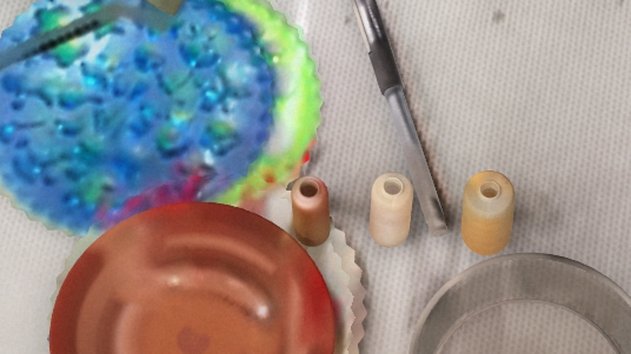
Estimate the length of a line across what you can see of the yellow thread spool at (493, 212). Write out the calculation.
Physical size: about 2.5 cm
Edges: (462, 211), (513, 214)
Apparent size = sqrt((513 - 462)^2 + (214 - 211)^2) = 51 px
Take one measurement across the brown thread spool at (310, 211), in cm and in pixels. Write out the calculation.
Physical size: about 1.9 cm
Edges: (293, 213), (329, 209)
Apparent size = sqrt((329 - 293)^2 + (213 - 209)^2) = 36 px
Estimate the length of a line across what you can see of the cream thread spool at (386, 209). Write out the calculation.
Physical size: about 2.0 cm
Edges: (371, 208), (410, 211)
Apparent size = sqrt((410 - 371)^2 + (211 - 208)^2) = 39 px
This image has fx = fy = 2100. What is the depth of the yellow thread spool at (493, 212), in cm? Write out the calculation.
Depth = focal length * physical size / apparent size = 2100 * 2.5 / 51 = 102.9 cm
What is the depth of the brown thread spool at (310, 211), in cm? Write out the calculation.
Depth = focal length * physical size / apparent size = 2100 * 1.9 / 36 = 110.8 cm
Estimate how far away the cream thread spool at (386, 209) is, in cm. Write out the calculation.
Depth = focal length * physical size / apparent size = 2100 * 2.0 / 39 = 107.7 cm
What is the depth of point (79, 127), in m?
1.136
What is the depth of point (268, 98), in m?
1.139
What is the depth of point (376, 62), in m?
1.138
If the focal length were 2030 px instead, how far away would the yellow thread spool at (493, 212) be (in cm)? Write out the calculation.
Depth = focal length * physical size / apparent size = 2030 * 2.5 / 51 = 99.5 cm
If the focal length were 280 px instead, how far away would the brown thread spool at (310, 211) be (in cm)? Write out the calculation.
Depth = focal length * physical size / apparent size = 280 * 1.9 / 36 = 14.8 cm
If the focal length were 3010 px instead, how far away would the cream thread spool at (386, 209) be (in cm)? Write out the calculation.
Depth = focal length * physical size / apparent size = 3010 * 2.0 / 39 = 154.4 cm
